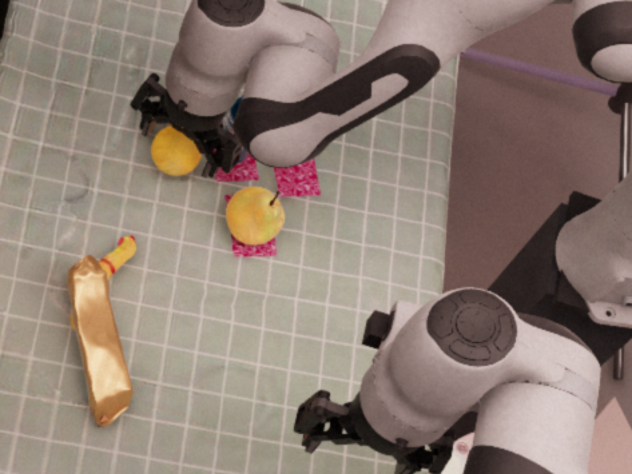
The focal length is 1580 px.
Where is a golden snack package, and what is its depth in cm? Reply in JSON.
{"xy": [95, 301], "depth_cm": 183.0}
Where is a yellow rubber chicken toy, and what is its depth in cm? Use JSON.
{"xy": [124, 253], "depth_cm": 190.8}
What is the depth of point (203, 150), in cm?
191.4
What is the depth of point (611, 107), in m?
2.948
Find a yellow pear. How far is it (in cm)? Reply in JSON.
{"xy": [259, 210], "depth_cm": 191.8}
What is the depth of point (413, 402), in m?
1.317
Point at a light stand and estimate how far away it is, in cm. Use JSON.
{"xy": [620, 106], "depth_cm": 292.9}
